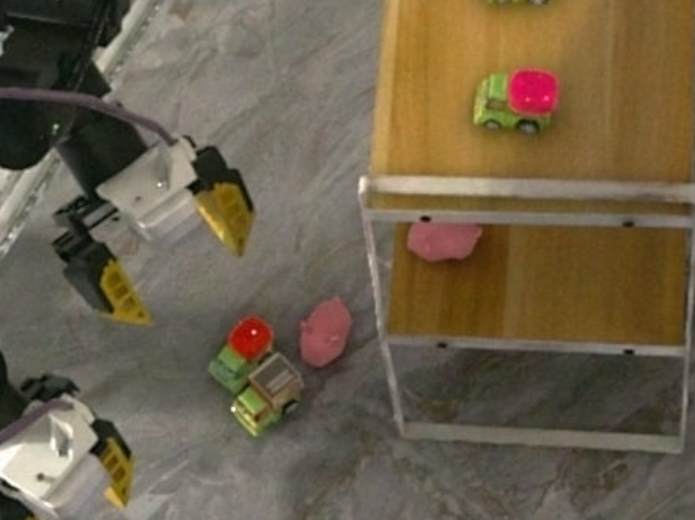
point (354, 178) z distance from camera	2.11 meters.
point (335, 216) to point (419, 481) straight line	0.23 meters.
range the green plastic toy at pixel (253, 354) to point (224, 446)	0.07 meters.
the pink plastic toy at pixel (315, 336) depth	2.03 meters.
nearer to lens (point (224, 446) / point (560, 190))	Point (560, 190).
the green plastic toy at pixel (253, 354) distance from viewpoint	2.02 meters.
point (651, 371) camera range	2.02 meters.
